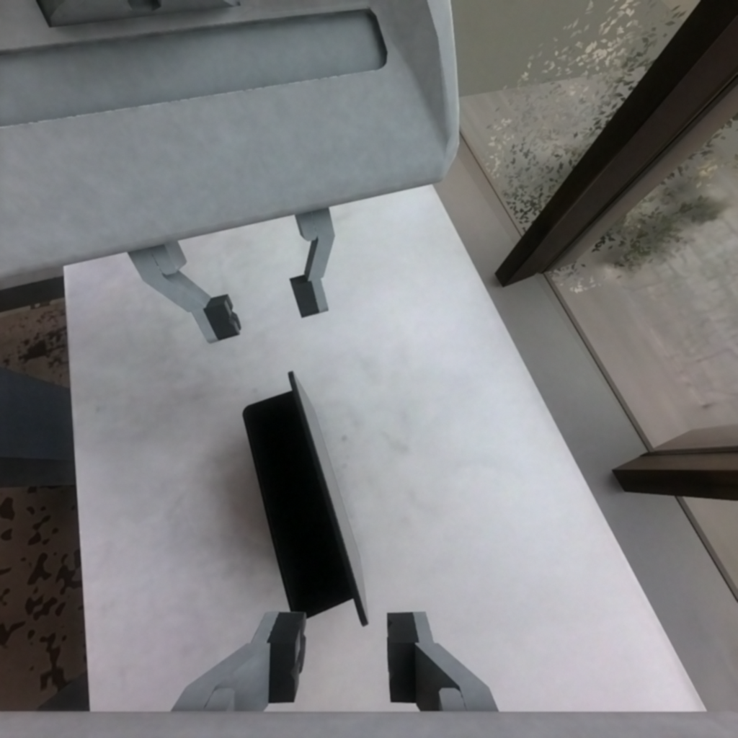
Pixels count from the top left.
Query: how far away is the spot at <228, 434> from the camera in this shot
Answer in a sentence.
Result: I'd estimate 26.0 cm.
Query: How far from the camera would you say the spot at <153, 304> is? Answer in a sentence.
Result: I'd estimate 29.4 cm.
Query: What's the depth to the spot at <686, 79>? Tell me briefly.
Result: Depth: 54.2 cm.
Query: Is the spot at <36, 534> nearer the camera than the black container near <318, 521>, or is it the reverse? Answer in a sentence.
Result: The black container near <318, 521> is nearer the lens.
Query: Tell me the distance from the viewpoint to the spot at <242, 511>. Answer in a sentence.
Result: I'd say 24.3 cm.
